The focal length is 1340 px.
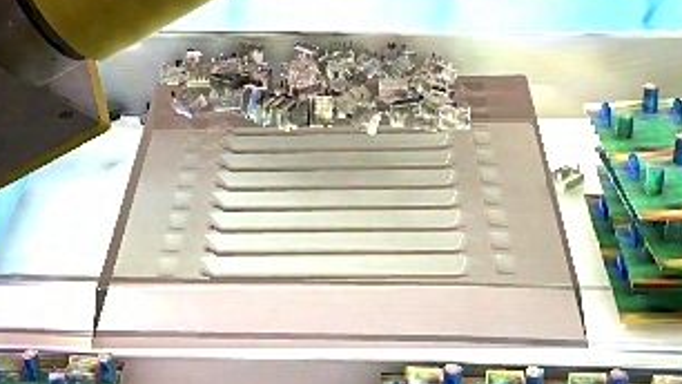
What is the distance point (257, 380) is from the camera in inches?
21.07

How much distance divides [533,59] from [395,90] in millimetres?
90

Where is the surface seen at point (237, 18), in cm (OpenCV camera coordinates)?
(-7.4, -12.4, 95.8)

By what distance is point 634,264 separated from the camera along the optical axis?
1.771 feet

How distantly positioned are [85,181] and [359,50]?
0.498 feet

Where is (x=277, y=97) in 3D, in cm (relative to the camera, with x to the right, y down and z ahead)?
(-2.9, -4.4, 62.1)

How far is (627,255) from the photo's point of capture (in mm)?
545

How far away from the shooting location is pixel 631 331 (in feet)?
1.749

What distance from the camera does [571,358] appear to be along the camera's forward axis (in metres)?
0.522

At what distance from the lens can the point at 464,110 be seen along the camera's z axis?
2.014 ft

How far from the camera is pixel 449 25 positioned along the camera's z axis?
954mm

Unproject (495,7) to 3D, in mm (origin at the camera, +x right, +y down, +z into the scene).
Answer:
(107, -128, 948)

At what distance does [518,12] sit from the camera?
3.111ft

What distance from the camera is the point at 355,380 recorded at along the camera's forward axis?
53.2cm

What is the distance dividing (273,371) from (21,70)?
0.694 feet
